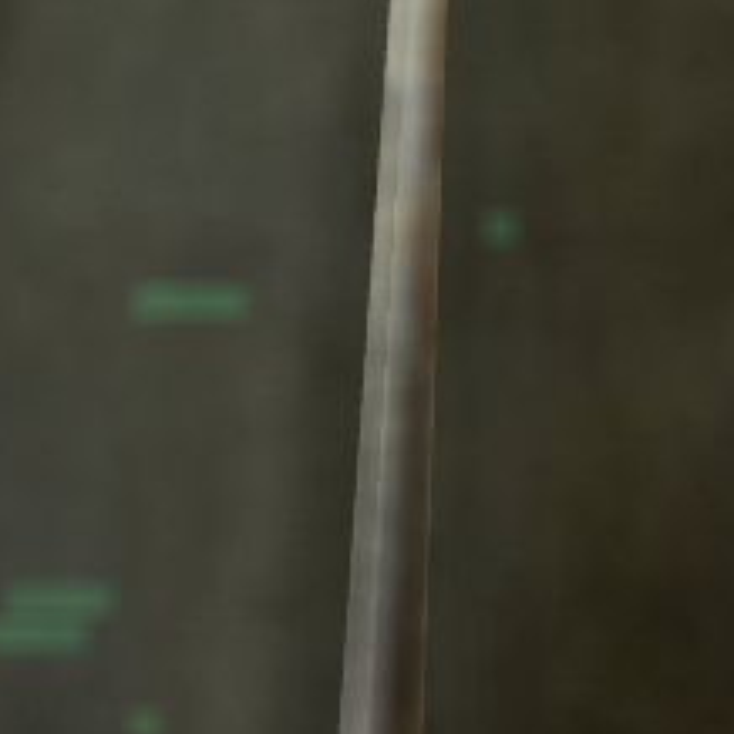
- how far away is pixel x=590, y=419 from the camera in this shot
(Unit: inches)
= 8.7
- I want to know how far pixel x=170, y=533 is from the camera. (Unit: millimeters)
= 198
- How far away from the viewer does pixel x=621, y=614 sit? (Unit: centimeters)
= 20.1
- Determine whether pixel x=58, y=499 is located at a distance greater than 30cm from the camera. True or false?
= False.
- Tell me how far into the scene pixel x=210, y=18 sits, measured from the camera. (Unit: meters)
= 0.260
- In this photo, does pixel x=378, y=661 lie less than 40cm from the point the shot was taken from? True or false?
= True.
